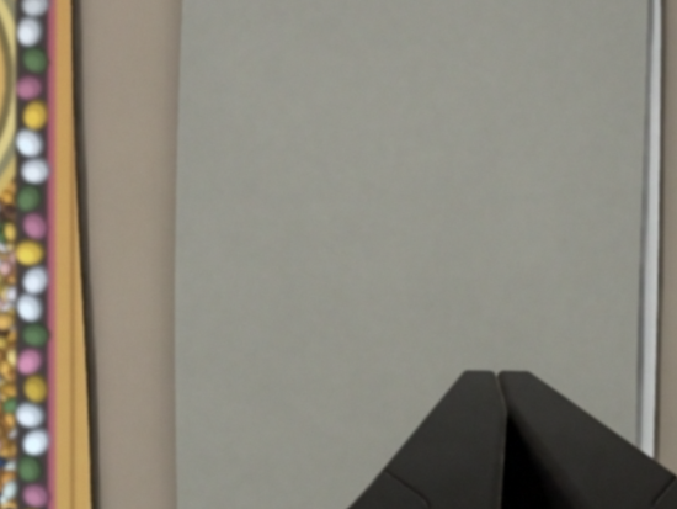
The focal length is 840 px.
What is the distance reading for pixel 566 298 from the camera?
0.25 meters

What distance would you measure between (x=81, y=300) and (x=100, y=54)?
0.07 meters

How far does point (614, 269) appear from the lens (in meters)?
0.25

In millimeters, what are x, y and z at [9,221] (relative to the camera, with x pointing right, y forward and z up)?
(-100, 263, 10)

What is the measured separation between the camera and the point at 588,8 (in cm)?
24.7

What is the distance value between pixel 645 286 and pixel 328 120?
107 mm

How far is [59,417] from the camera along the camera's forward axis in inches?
10.31

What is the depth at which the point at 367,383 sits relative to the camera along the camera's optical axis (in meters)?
0.25

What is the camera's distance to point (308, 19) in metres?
0.25

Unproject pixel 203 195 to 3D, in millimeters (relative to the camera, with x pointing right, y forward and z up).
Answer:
(-40, 256, 17)

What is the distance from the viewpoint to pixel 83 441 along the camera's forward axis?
0.26 m

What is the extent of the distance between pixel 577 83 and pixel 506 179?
3.5 centimetres

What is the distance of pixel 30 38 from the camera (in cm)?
26.2

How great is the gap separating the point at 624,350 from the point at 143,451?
0.15 metres

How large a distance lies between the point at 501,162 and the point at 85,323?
5.35 inches

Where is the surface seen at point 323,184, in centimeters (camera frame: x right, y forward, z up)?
(-0.4, 25.3, 2.1)

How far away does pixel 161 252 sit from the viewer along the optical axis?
261 mm
